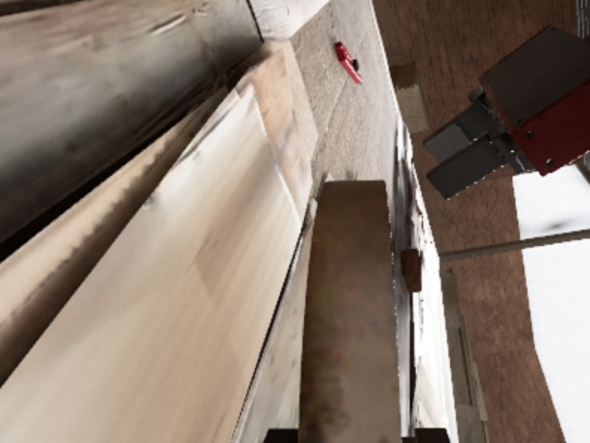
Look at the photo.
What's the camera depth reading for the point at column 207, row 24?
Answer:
Roughly 31.1 cm
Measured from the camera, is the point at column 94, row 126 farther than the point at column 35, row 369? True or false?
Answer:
True
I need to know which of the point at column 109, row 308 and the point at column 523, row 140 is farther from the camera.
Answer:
The point at column 523, row 140
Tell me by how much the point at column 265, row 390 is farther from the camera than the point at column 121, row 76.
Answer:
Roughly 7.3 cm
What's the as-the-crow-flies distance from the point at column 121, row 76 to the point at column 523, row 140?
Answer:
Roughly 24.7 cm
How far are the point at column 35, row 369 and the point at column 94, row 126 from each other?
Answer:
Roughly 10.3 cm
